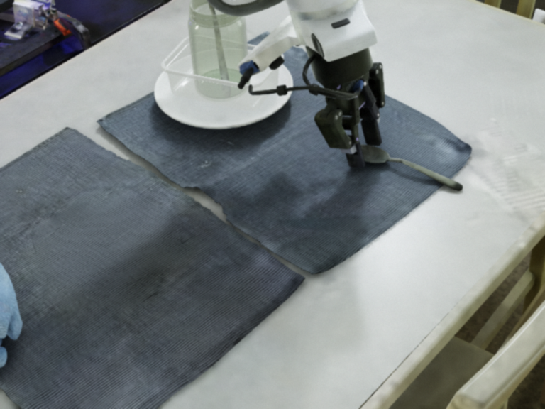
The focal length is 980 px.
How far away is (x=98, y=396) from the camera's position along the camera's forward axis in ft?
3.323

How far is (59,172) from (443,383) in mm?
607

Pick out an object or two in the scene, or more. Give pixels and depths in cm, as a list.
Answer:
- metal utensil (375,156): 128.3 cm

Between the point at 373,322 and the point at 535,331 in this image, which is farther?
the point at 373,322

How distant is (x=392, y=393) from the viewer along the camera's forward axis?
1.006 meters

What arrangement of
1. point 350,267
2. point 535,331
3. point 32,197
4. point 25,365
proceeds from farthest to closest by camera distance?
1. point 32,197
2. point 350,267
3. point 25,365
4. point 535,331

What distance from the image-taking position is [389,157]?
4.173 feet

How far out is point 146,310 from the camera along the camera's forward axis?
1101 millimetres

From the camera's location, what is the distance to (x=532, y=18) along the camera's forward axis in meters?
2.101

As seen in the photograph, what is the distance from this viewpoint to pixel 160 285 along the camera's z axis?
113.0 centimetres

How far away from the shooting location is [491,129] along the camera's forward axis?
1.327 m

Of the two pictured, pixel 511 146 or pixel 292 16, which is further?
pixel 511 146

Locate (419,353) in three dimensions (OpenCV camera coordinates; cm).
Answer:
(15.5, 15.8, 104.1)

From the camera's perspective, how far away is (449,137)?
1.314 m

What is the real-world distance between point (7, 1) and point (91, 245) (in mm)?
573

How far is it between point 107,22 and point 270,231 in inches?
24.13

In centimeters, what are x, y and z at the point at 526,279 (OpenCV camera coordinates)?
(48.5, 14.3, 187.3)

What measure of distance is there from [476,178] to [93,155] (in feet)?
1.662
